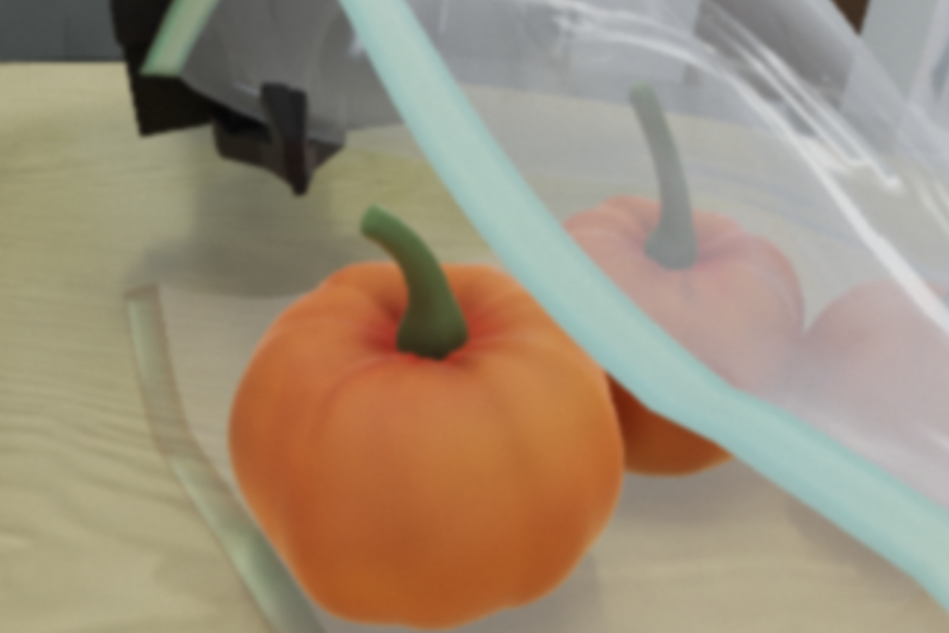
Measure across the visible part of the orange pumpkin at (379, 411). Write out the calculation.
Physical size: about 7.5 cm
Endpoints: (272, 323), (573, 571)
Size in the image = sqrt((573 - 272)^2 + (571 - 323)^2) = 390 px
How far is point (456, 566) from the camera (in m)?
0.14
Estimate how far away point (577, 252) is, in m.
0.07
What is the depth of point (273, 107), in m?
0.20
